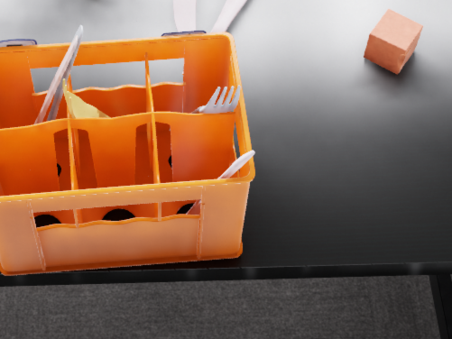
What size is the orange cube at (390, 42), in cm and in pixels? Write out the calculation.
Actual size ≈ 4.9 cm
Edges: (380, 65), (404, 16)
Apparent size = √((404 - 380)² + (65 - 16)²) = 55 px
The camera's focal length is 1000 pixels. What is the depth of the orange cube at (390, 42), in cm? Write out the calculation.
Distance = focal length × actual size / apparent size = 1000 × 4.9 / 55 = 89.1 cm
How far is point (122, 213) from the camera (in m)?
0.828
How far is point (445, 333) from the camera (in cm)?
138.1
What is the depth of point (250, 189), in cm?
84.0
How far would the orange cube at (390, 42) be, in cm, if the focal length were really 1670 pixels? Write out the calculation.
Distance = focal length × actual size / apparent size = 1670 × 4.9 / 55 = 148.8 cm
